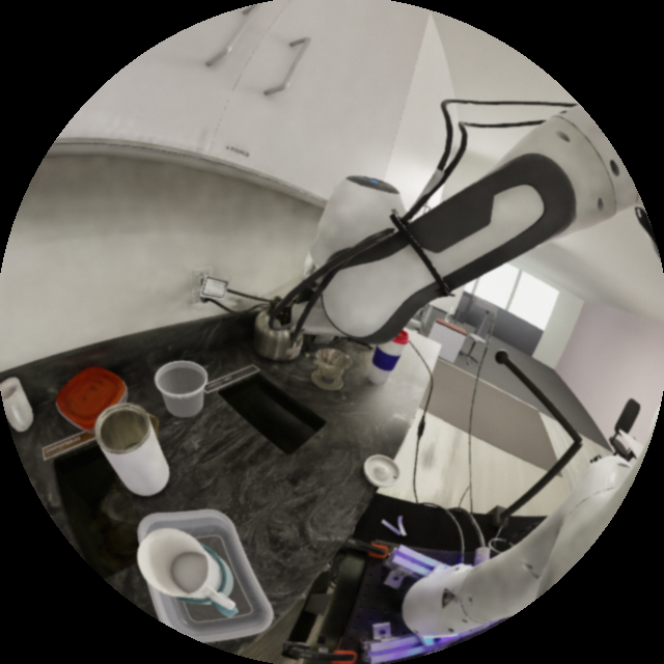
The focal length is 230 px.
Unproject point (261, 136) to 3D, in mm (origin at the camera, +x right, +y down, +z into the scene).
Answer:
(-82, -230, 196)

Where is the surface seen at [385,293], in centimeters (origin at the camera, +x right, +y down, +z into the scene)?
(4.2, -3.1, 17.7)

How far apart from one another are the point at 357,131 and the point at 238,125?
0.844ft

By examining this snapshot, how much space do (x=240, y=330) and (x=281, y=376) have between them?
9.18 inches

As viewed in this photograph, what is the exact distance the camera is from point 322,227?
277 mm

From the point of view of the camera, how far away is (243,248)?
634mm

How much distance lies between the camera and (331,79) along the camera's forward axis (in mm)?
203

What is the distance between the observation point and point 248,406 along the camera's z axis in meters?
0.838

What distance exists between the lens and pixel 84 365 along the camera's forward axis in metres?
0.309

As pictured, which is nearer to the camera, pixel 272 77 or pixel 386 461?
pixel 272 77

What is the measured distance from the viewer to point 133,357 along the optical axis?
43.1 cm

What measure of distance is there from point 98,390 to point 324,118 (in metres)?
0.646

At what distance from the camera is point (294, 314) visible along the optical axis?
1.005ft

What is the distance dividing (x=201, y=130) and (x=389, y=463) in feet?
2.051

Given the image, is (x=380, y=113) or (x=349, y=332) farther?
(x=380, y=113)

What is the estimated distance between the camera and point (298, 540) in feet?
0.830

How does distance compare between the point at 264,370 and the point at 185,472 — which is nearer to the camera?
the point at 185,472
